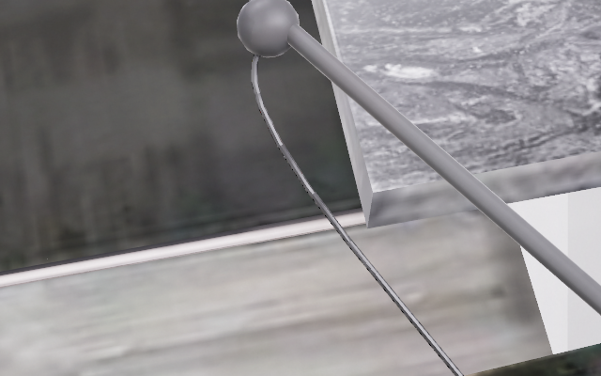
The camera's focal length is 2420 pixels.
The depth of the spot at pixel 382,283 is 1.49 m.
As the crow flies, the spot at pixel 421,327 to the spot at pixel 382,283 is 0.04 m.
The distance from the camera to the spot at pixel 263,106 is 1.50 m.
